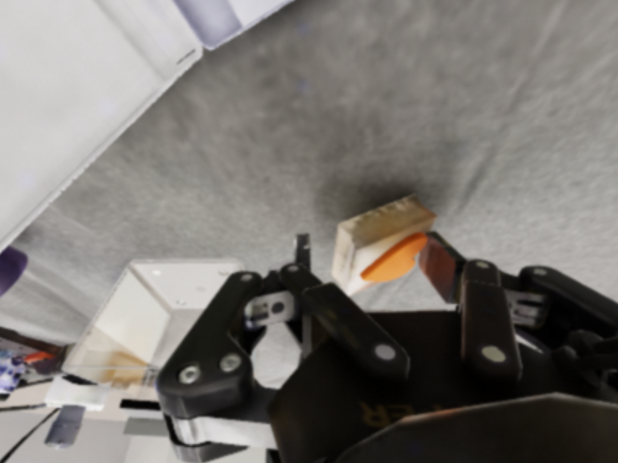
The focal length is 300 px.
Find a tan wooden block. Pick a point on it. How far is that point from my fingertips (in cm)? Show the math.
Where the fingertips would meet: pixel (364, 246), depth ≈ 17.2 cm
Tan wooden block: pixel (390, 235), depth ≈ 14.3 cm
Forward = object depth - fingertip depth = 14.3 - 17.2 = -2.9 cm
Right of the fingertips ≈ 0.6 cm
Down from the fingertips ≈ -0.6 cm
Straight-line distance = √(forward² + right² + down²) = √((-2.9)² + 0.6² + (-0.6)²) = 3.0 cm
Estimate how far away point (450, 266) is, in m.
0.132
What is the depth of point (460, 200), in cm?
16.4
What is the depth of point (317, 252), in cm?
20.7
